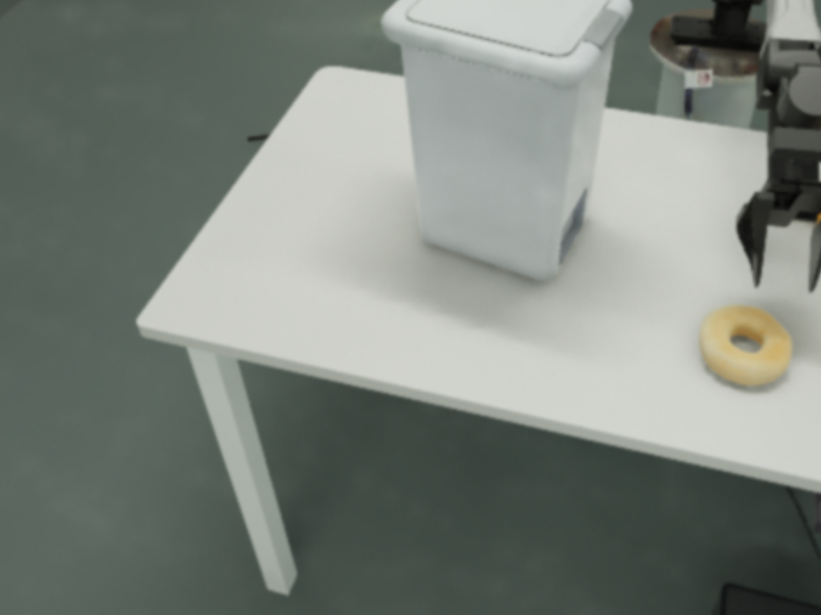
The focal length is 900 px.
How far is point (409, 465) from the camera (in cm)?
180.0
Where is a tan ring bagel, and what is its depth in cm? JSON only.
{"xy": [753, 327], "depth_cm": 106.3}
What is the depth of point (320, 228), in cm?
122.9
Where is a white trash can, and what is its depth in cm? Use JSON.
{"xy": [519, 208], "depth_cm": 108.4}
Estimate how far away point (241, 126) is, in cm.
265.2
